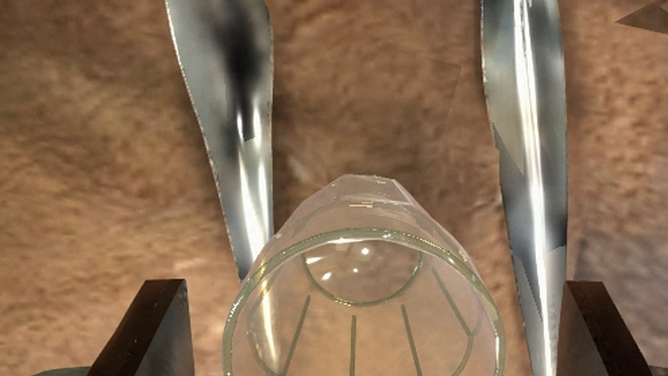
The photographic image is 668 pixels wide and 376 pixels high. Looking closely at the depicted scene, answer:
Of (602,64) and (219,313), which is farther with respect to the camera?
(219,313)

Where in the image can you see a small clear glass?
(365, 364)

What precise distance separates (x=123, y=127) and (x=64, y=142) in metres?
0.014

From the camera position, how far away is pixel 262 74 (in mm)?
201

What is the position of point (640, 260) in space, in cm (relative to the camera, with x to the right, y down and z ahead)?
(7.2, 1.7, 20.7)

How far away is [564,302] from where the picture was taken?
15.3 centimetres

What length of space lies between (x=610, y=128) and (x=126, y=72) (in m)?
0.112

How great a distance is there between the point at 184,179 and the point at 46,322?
0.053 meters

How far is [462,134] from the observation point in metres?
0.207

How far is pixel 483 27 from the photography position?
0.196m

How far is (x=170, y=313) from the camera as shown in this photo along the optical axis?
147mm

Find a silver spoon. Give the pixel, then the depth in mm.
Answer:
(234, 73), 200 mm

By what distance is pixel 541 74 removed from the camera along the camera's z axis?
199mm

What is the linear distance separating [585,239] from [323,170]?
6.6 centimetres

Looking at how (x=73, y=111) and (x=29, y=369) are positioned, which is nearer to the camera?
(x=73, y=111)

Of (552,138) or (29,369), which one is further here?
(29,369)

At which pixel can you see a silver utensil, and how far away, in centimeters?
(526, 194), 21.0 centimeters

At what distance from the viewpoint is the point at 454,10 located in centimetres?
20.0

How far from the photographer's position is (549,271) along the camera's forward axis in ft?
0.710

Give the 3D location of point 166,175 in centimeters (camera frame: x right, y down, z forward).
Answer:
(-3.9, -0.3, 21.3)
